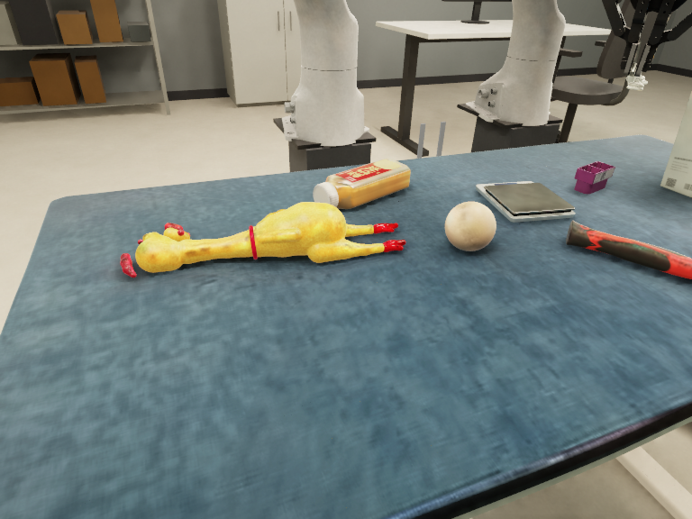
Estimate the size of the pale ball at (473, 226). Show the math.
True size ≈ 6.2 cm
Endpoints: (445, 226), (496, 226)
Apparent size = 496 − 445 = 51 px
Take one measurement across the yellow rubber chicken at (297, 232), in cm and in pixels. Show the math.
True size ≈ 32.2 cm
Endpoints: (137, 242), (397, 227)
Apparent size = √((397 − 137)² + (242 − 227)²) = 260 px
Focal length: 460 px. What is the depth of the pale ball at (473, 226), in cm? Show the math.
Depth = focal length × true size ÷ apparent size = 460 × 6.2 ÷ 51 = 55.9 cm
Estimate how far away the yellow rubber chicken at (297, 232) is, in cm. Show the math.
Depth = focal length × true size ÷ apparent size = 460 × 32.2 ÷ 260 = 57.0 cm
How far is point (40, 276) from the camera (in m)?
0.519
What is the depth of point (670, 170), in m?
0.766
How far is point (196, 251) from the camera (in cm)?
53.4
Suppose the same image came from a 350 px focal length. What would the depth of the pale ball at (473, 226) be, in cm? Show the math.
Depth = focal length × true size ÷ apparent size = 350 × 6.2 ÷ 51 = 42.5 cm
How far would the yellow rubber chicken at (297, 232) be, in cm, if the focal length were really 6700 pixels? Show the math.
Depth = focal length × true size ÷ apparent size = 6700 × 32.2 ÷ 260 = 829.8 cm
